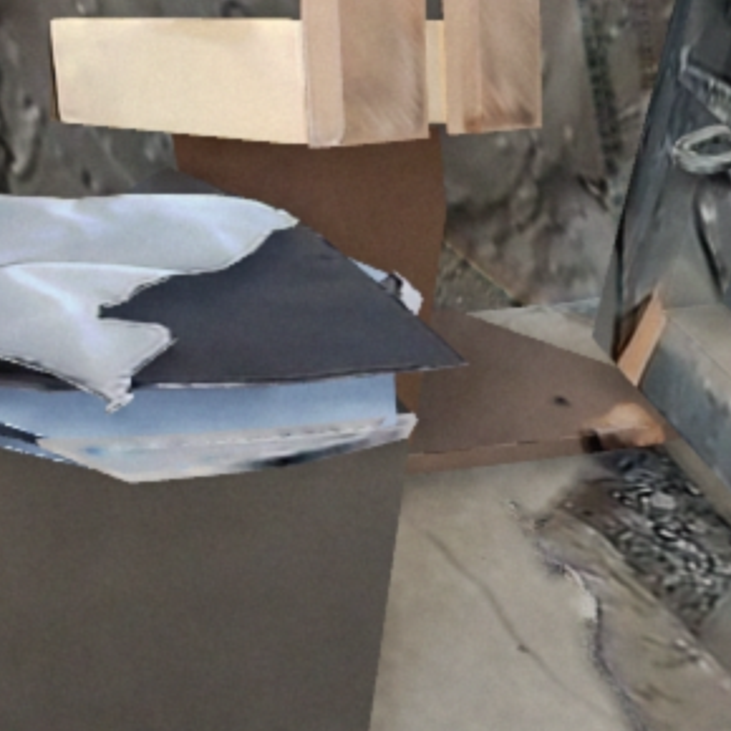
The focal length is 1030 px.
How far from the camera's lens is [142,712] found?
0.411m

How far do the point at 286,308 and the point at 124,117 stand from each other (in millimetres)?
147

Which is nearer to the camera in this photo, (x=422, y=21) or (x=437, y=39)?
(x=422, y=21)

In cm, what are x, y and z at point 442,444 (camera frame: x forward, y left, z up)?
(65.3, -4.7, -5.0)

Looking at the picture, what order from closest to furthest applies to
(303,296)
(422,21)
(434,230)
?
1. (303,296)
2. (422,21)
3. (434,230)

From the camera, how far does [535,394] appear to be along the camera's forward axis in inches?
28.10

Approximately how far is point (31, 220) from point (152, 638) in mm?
181

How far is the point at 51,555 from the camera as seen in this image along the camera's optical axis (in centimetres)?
35.5

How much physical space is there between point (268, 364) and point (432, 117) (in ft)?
0.667

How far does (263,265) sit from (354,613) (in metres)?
0.144

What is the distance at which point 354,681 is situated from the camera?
436mm

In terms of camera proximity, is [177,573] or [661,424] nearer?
[177,573]

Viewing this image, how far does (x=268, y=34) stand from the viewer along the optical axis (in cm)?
40.7

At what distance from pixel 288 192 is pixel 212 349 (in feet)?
0.477

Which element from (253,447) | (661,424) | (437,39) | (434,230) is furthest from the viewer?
(661,424)

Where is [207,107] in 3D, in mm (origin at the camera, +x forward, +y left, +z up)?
(433, 67, 109)

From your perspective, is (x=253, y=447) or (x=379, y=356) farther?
(x=379, y=356)

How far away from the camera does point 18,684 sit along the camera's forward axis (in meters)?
0.384

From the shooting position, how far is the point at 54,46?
0.480m

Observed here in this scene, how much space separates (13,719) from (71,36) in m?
0.302

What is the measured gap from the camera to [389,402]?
357 mm

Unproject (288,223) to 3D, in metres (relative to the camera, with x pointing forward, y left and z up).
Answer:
(0.424, 0.032, 0.059)

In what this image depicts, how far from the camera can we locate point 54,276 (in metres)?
0.365
